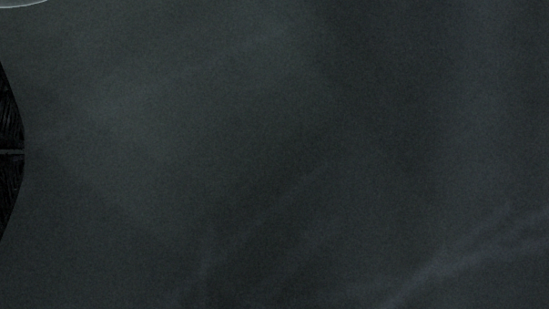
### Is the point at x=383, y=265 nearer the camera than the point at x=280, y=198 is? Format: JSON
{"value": false}

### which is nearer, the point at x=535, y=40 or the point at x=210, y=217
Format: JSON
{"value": "point at x=210, y=217"}

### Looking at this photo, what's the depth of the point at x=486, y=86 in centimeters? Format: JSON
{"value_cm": 55.0}

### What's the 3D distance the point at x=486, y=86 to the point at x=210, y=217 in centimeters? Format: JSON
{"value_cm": 28.2}

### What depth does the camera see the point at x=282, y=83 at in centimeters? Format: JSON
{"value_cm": 38.5}

